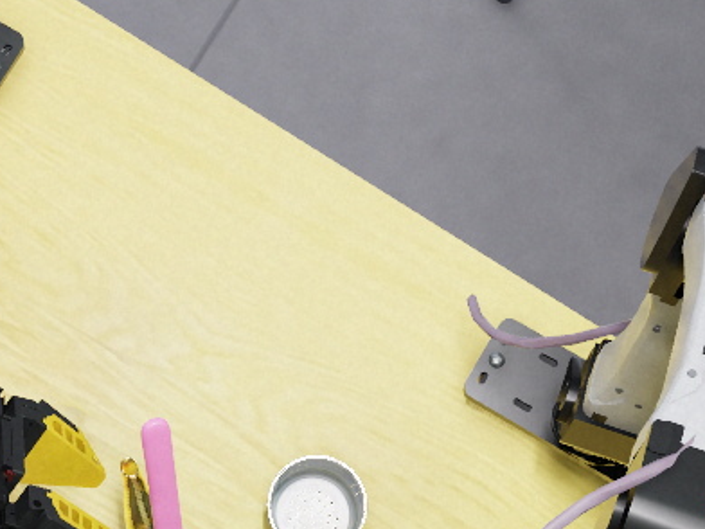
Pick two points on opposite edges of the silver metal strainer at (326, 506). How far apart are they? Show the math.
True size ≈ 7.3 cm
Endpoints: (266, 506), (366, 506)
Apparent size = 366 − 266 = 100 px
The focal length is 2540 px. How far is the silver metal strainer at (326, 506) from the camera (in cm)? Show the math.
Depth = focal length × true size / apparent size = 2540 × 7.3 / 100 = 185.4 cm
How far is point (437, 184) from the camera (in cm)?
272.5
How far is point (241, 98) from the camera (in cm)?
275.3
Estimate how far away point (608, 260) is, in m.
2.70
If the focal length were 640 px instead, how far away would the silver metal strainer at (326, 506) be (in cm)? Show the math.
Depth = focal length × true size / apparent size = 640 × 7.3 / 100 = 46.7 cm
